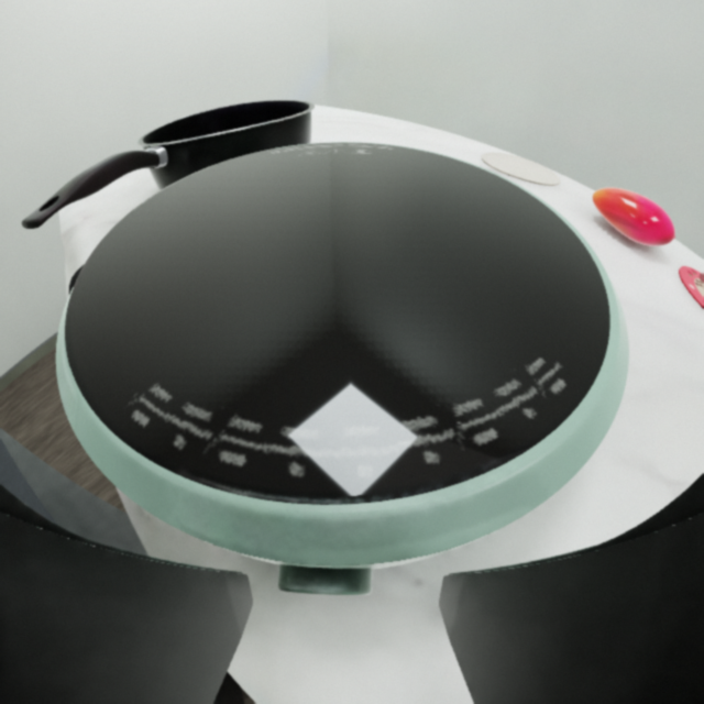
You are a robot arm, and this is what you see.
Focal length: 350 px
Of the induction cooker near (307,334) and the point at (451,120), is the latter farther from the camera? Yes.
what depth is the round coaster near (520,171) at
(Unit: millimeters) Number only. 399
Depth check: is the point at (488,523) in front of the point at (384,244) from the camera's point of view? Yes.
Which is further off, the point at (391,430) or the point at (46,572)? point at (391,430)
